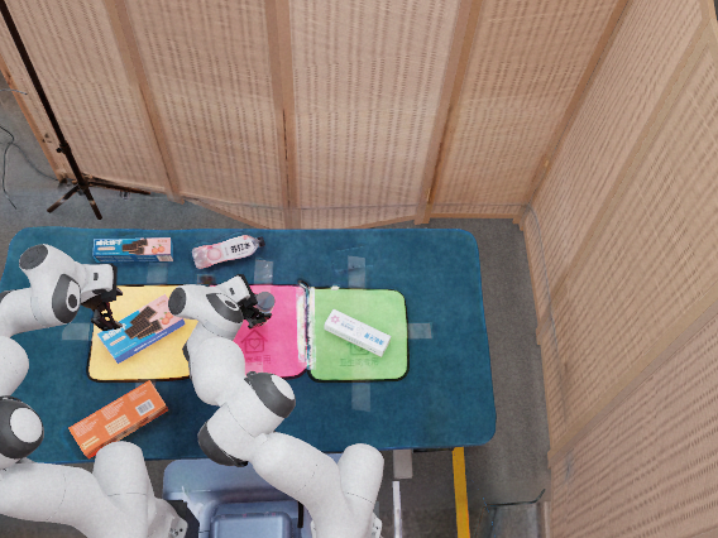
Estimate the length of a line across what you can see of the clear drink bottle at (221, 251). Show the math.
Actual span: about 19.5 cm
Edge pixels: (193, 259), (258, 242)
Span in the image = sqrt((258 - 193)^2 + (259 - 242)^2) = 67 px
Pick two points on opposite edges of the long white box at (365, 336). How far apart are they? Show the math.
Actual span: about 19.5 cm
Edge pixels: (327, 318), (387, 347)
Span in the image = sqrt((387 - 327)^2 + (347 - 318)^2) = 67 px
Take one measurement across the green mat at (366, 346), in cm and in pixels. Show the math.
Actual span: about 39.8 cm
Edge pixels: (307, 288), (400, 380)
Span in the image = sqrt((400 - 307)^2 + (380 - 288)^2) = 131 px
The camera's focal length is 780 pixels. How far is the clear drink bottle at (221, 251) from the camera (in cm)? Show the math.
Distance = focal length * actual span / span in the image = 780 * 19.5 / 67 = 227.0 cm
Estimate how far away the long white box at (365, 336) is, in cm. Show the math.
Distance = focal length * actual span / span in the image = 780 * 19.5 / 67 = 227.0 cm
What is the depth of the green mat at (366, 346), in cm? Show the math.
Distance = focal length * actual span / span in the image = 780 * 39.8 / 131 = 237.0 cm
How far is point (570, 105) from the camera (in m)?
2.730
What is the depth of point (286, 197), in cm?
292.6
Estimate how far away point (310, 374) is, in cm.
225.2
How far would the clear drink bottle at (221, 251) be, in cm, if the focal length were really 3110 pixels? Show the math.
Distance = focal length * actual span / span in the image = 3110 * 19.5 / 67 = 905.1 cm
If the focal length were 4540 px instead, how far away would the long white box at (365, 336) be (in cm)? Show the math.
Distance = focal length * actual span / span in the image = 4540 * 19.5 / 67 = 1321.3 cm
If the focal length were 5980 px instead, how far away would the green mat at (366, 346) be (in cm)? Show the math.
Distance = focal length * actual span / span in the image = 5980 * 39.8 / 131 = 1816.8 cm
